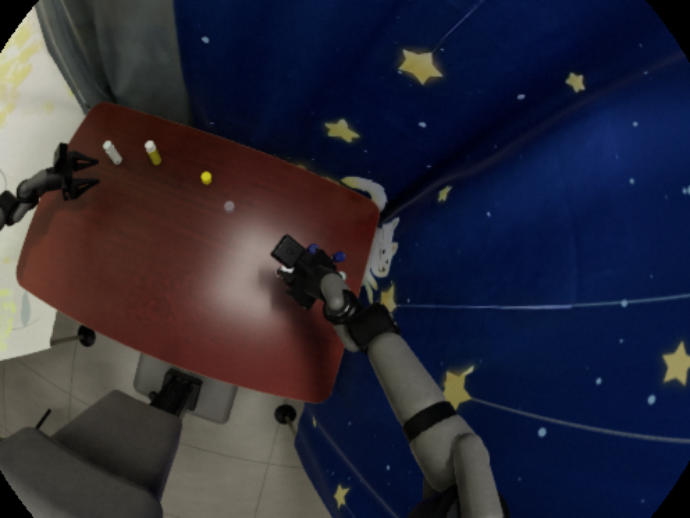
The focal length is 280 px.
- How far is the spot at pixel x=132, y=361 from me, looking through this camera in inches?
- Approximately 40.7 in
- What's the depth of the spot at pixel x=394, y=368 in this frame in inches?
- Approximately 12.0 in
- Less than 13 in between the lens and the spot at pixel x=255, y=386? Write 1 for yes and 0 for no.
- 0
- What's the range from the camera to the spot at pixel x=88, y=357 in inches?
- Approximately 36.5 in
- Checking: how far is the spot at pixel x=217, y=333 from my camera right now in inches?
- Approximately 23.3 in
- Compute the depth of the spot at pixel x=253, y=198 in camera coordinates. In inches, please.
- Approximately 26.5 in
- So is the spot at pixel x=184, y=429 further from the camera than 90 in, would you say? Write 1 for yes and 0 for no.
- 0
